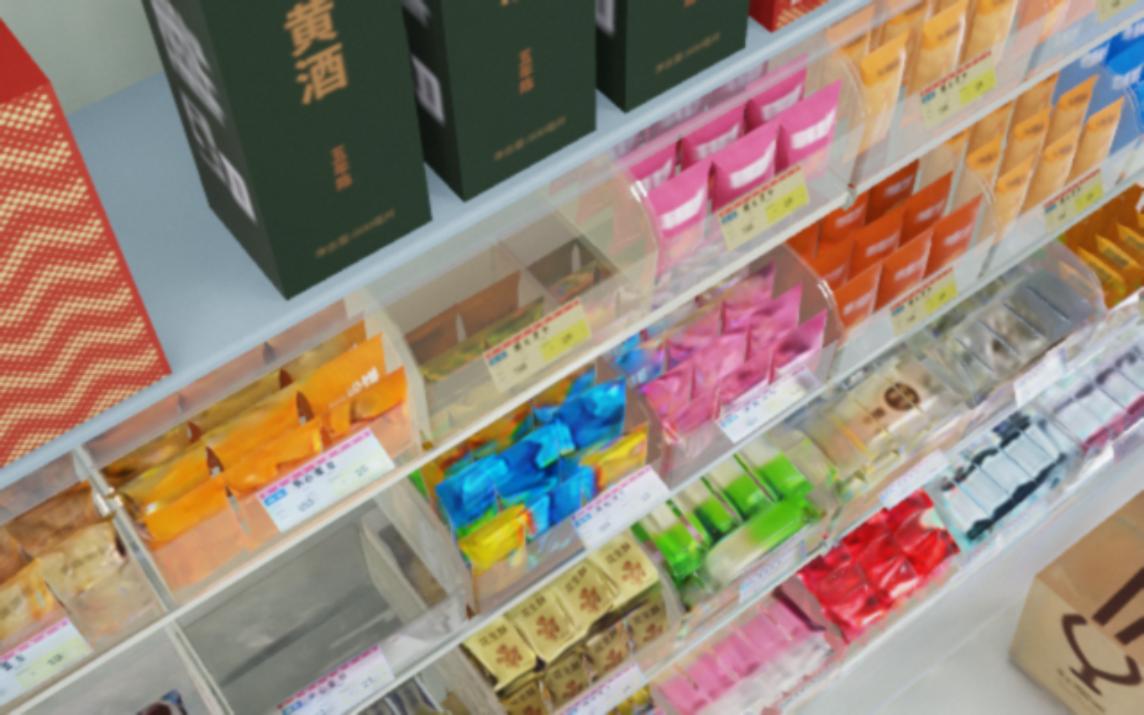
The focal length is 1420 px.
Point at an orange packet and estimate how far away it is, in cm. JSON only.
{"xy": [290, 449], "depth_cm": 108.2}
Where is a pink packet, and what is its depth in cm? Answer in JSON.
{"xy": [712, 671], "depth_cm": 188.7}
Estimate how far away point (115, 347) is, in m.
0.901
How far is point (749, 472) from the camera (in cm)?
180.4
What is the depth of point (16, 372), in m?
0.862
